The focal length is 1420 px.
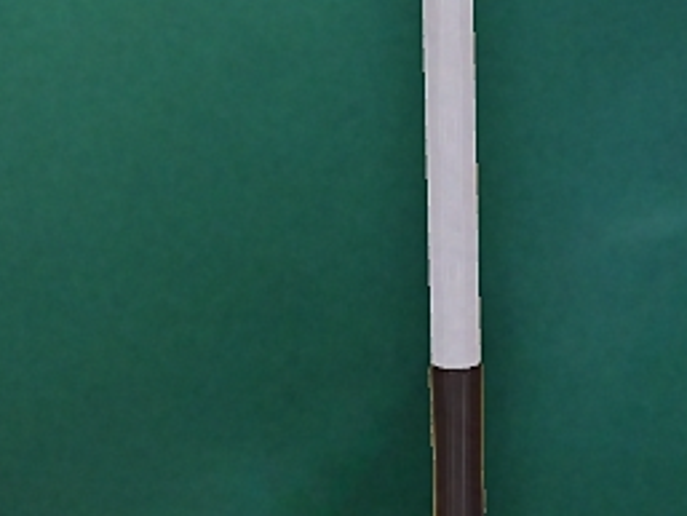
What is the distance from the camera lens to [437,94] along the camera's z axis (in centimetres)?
22.8

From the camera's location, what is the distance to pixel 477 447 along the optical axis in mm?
241

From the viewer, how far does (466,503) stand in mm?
242

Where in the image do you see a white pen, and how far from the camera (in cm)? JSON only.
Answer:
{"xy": [455, 509], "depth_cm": 24.2}

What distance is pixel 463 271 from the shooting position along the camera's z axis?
23.4 centimetres

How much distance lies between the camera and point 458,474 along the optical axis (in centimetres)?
24.1

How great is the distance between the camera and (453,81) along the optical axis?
0.23m

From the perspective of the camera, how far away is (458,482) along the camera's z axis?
9.50 inches

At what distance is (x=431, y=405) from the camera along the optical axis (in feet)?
0.79

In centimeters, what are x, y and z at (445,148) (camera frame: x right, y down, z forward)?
(1.7, -1.8, 22.9)
